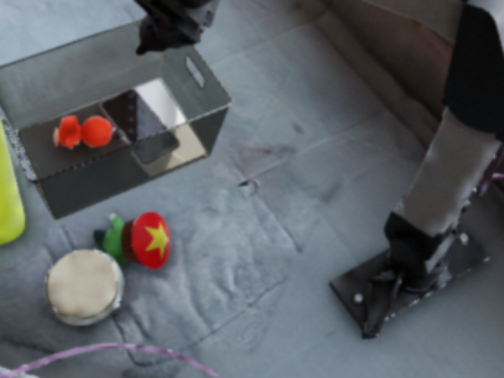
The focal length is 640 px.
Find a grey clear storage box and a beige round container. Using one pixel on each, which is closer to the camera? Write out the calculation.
Grey clear storage box: pixel (44, 94), depth: about 98.1 cm
Beige round container: pixel (87, 274), depth: about 82.9 cm
Compare the depths: 82.9 < 98.1
Closer: beige round container
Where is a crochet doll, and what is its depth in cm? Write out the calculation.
Location: (131, 246)
Edges: (93, 240), (169, 240)
Size in pixels = 169 - 93 = 76 px
Real size: about 10.6 cm
Depth = focal length * real size / size in pixels = 640 * 10.6 / 76 = 89.3 cm
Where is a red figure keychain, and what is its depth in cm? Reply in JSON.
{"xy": [100, 135], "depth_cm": 95.4}
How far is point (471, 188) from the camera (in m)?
0.657
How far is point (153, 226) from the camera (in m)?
0.856
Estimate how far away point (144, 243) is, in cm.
84.2
